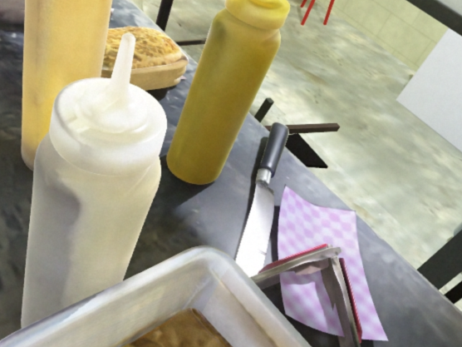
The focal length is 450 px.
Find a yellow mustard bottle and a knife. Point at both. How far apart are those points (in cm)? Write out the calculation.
Yellow mustard bottle: at (219, 64), depth ~ 39.6 cm
Knife: at (259, 233), depth ~ 46.6 cm
Offset in the image plane ~ 16.2 cm
Depth offset = 46.6 - 39.6 = 7.0 cm
Straight-line distance = sqrt(offset in the image plane**2 + depth offset**2) = sqrt(16.2**2 + 7.0**2) = 17.6 cm
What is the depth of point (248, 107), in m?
0.435
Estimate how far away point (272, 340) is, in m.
0.288
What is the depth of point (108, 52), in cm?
53.0
